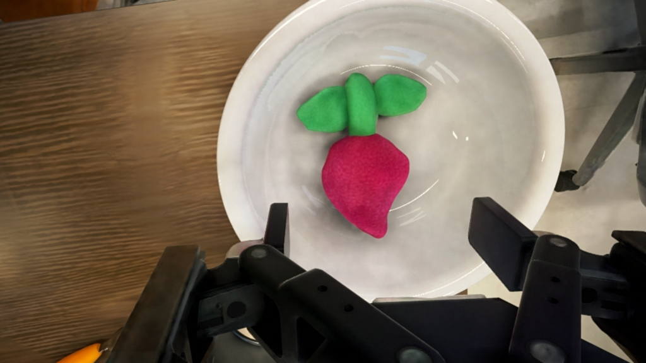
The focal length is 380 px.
Estimate how far from the lens point 444,194 is.
=> 0.300 m
distance from point 183,223 to point 515,111?
=> 0.256 m
What is the depth value of point 468,203?
=> 0.288 m
Between point 255,256 and point 183,223, how much farther out is the latter?
=> 0.196 m
Point 57,104 further away than point 158,288?
=> yes
Less than 0.12 m from the camera: is that where point 515,111 is?
=> no
Find the distance between point 57,104 and point 158,288.
=> 0.245 m
